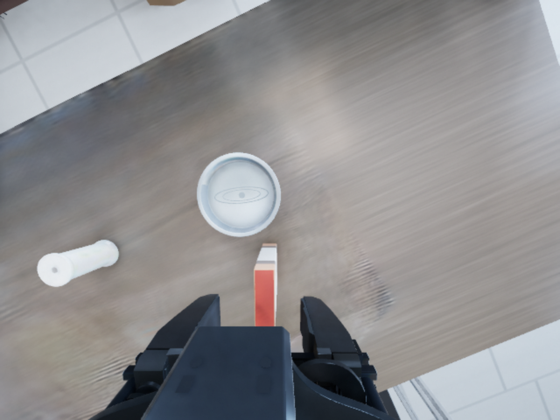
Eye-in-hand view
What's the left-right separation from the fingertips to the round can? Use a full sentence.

Taken left-right from the claw, the round can is located 0.9 cm left.

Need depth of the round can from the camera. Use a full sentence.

From the lens, the round can is about 14.9 cm away.

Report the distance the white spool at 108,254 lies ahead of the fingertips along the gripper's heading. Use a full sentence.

In the gripper's forward direction, the gap from the tips to the white spool measures 7.8 cm.

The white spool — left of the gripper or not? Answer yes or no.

Yes

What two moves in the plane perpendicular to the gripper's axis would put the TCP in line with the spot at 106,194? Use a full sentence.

Lining up the fingers on the spot at 106,194 means moving them 17.6 cm left and 7.2 cm up.

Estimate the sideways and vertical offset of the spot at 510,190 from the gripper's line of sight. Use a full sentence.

Lining up the fingers on the spot at 510,190 means moving them 26.1 cm right and 7.7 cm up.

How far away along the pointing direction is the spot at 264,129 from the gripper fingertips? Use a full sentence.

The forward offset of the spot at 264,129 from the gripper's fingertips along the approach axis is 9.2 cm.

